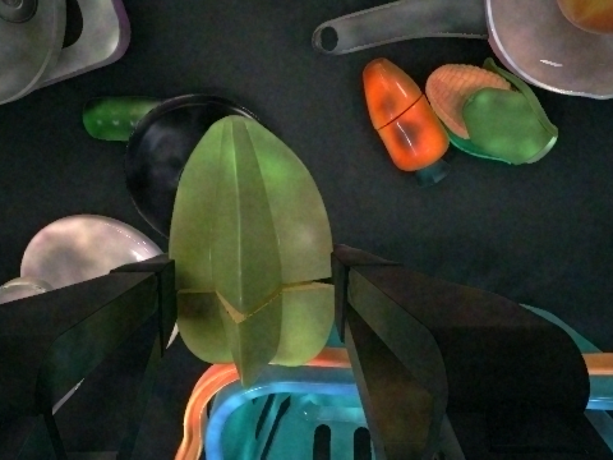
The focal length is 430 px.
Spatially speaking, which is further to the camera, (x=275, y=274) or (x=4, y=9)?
(x=4, y=9)

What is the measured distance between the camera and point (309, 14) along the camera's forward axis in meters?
0.26

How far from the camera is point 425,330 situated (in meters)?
0.07

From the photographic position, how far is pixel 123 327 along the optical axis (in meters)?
0.09

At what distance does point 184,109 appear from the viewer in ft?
0.88

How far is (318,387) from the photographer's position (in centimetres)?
19.9

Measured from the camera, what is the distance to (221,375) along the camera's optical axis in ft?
0.68

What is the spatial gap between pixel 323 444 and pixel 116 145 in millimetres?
305

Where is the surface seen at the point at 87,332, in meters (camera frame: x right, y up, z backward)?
(-0.038, -0.018, -0.072)

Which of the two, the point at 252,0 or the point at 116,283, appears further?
the point at 252,0

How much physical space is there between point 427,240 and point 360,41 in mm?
144

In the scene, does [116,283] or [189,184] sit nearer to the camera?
[116,283]

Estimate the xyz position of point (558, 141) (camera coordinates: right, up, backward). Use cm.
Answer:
(15.5, 5.5, -28.2)

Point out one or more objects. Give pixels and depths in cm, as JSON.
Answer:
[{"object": "green toy", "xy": [226, 254], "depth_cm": 10.9}, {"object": "green vegetable", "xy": [101, 115], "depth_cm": 28.1}, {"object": "orange carrot", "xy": [415, 130], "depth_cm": 25.2}]

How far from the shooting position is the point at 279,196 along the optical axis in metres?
0.12

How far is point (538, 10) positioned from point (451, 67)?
6.0 centimetres

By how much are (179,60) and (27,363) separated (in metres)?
0.26

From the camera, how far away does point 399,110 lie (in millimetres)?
250
